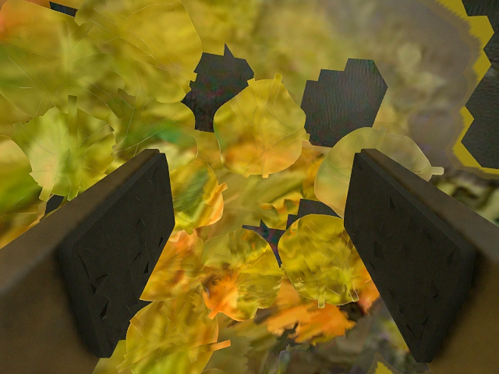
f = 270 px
1. How far apart are the jaw tips and the spot at pixel (184, 327)? Give it in inches.
Around 4.4 inches.
2. How much do the fingers need to go left or right to get in line with the spot at pixel (367, 298)? Give it in inches.
Right by 2.6 inches.
3. Robot self-check: advance 3 inches in gripper direction; still short of the spot at pixel (367, 298)? Return a boolean.
False
4. How do I reposition the tool tip sideways and up or down so it's aimed at the spot at pixel (155, 35)? Give it in inches.
Left by 1.7 inches / up by 1.7 inches.
5. In the robot's wrist image, does the tool tip move up or down to aim at the spot at pixel (367, 298)?
Down.
6. remaining fingertip advance to the spot at pixel (155, 35)? Give it in inches.
Around 2.2 inches.
